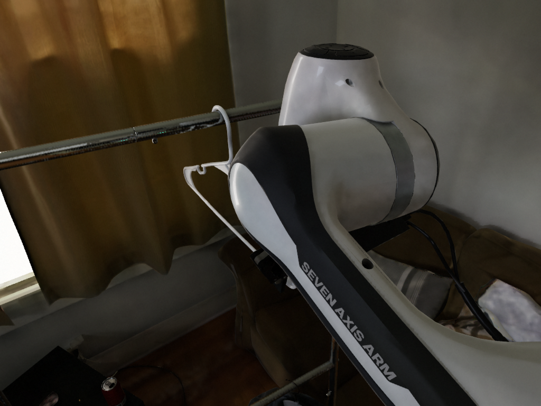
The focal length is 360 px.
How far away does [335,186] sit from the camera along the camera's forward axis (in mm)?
256

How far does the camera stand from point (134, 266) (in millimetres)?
1791

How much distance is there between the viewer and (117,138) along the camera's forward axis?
0.505 m

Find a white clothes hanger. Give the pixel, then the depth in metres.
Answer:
[220,164], 0.639 metres

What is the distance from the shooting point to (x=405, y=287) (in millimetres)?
1572

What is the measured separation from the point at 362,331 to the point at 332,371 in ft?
3.142

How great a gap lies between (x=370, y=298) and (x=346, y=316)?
2.0 cm

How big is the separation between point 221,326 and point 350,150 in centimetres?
217.5

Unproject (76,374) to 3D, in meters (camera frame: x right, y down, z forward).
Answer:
(-0.822, 0.724, 1.542)

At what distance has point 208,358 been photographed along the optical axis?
6.769 ft

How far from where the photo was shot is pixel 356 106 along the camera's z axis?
30.9cm

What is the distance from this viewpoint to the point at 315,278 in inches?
9.21

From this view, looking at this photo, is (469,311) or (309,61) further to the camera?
(469,311)

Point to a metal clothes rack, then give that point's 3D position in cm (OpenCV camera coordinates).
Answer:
[29, 155], at (-30.6, -6.0, 46.3)

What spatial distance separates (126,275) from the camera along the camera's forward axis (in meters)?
1.778

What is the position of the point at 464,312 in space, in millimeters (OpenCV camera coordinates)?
(744, 419, 1399)

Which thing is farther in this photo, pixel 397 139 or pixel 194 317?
pixel 194 317

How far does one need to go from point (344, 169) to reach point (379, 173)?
1.23 inches

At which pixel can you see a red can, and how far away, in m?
(109,388), 1.346 m

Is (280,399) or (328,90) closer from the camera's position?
(328,90)
